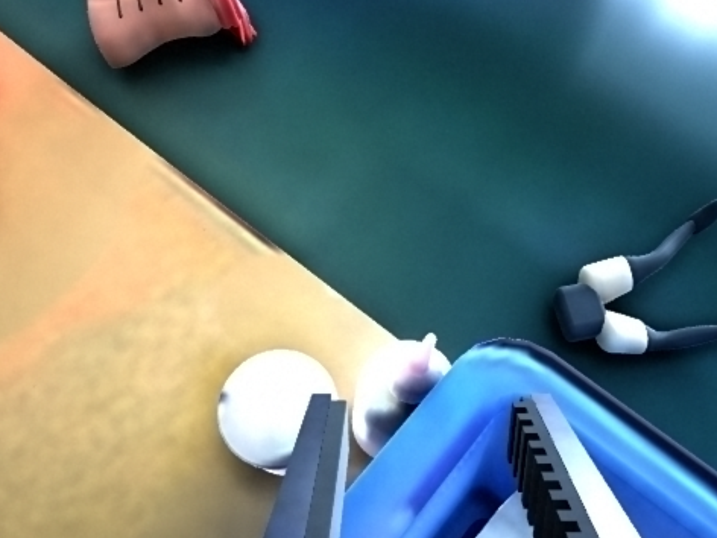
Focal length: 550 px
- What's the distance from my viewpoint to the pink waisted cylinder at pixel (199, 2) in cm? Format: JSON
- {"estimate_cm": 31.3}
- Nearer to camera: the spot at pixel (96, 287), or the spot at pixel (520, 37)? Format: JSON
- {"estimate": "spot at pixel (96, 287)"}
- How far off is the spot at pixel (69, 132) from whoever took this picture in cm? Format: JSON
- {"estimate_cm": 29.7}
